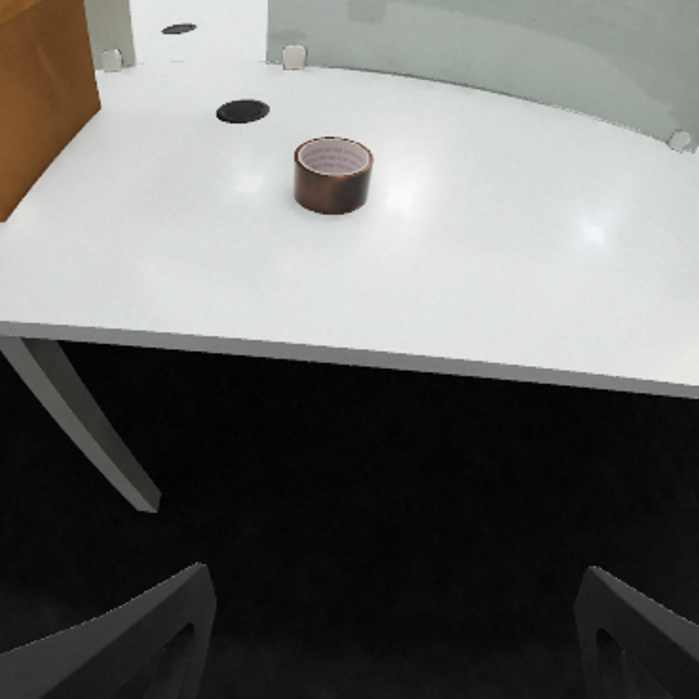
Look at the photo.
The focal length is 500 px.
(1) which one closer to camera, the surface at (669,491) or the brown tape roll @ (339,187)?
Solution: The nearer one is the brown tape roll @ (339,187).
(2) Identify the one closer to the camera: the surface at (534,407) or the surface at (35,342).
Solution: Looks like the surface at (35,342).
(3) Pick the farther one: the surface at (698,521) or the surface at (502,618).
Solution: The surface at (698,521) is deeper.
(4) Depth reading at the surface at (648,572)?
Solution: 1001 millimetres, roughly.
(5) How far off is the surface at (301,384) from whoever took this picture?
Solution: About 1257 millimetres from the camera.
